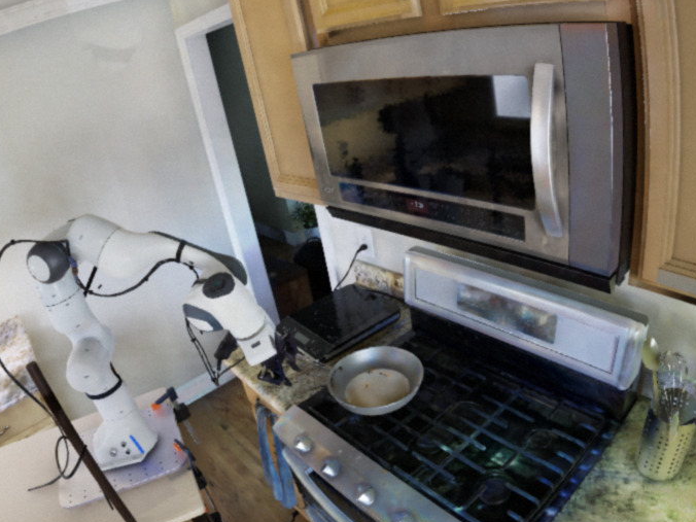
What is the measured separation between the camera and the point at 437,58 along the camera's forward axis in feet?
2.673

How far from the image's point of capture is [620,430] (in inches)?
42.46

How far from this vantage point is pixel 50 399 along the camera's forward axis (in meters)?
0.893

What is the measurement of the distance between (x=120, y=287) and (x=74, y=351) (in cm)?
142.8

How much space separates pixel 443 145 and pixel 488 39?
0.225 meters

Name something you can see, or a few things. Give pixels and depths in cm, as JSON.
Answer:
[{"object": "microwave door", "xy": [458, 109], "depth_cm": 83.1}, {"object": "stove grate", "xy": [557, 483], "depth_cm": 97.5}, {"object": "silver frying pan", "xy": [369, 388], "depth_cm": 137.4}, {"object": "induction cooker", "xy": [353, 313], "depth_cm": 168.7}]

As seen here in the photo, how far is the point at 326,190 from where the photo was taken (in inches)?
48.49

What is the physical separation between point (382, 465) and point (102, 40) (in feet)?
7.473

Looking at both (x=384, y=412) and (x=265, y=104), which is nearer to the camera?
(x=384, y=412)

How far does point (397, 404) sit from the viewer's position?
123.9cm

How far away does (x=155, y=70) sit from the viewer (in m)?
2.340

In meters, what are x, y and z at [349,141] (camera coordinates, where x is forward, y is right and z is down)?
(1.087, 0.005, -0.265)

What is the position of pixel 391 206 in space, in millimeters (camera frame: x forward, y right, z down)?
(1075, 95, -118)

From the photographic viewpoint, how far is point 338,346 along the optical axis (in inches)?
60.39

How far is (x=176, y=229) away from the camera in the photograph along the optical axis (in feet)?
8.629

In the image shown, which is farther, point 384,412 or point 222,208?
point 222,208

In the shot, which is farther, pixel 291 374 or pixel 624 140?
pixel 291 374

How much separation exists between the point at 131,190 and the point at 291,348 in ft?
5.452
